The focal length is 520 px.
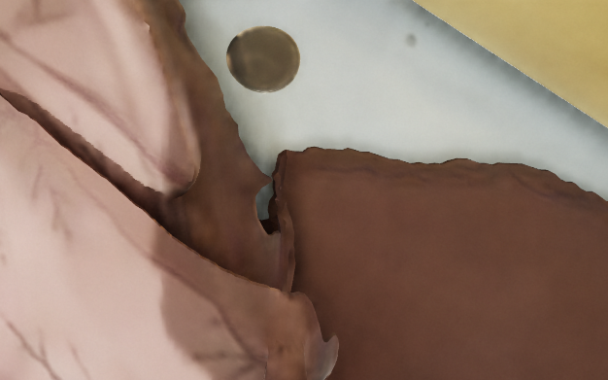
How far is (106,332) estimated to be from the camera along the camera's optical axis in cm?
12.9

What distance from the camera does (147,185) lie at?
0.443 feet

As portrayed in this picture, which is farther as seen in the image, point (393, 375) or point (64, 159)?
point (393, 375)

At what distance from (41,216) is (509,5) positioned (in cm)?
14.0

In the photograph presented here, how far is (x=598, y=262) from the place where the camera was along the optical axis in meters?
0.173

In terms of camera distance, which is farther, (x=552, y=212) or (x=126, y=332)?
(x=552, y=212)

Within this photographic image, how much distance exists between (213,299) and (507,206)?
10.9cm

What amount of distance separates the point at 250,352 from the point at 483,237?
98 millimetres

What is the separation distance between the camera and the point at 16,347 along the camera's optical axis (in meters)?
0.139

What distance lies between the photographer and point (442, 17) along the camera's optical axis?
0.169 metres

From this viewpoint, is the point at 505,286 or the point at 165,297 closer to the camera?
the point at 165,297

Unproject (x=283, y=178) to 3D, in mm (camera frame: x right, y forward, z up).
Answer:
(-7, 179, 4)

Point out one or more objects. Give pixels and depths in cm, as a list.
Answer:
- small round disc (251, 53): 18.5 cm

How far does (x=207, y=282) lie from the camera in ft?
0.390

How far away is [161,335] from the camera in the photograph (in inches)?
4.82

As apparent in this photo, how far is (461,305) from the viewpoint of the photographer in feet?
0.566

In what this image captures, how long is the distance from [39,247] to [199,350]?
2.18 inches

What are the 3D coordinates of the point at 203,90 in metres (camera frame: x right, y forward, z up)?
(-0.031, 0.157, 0.030)
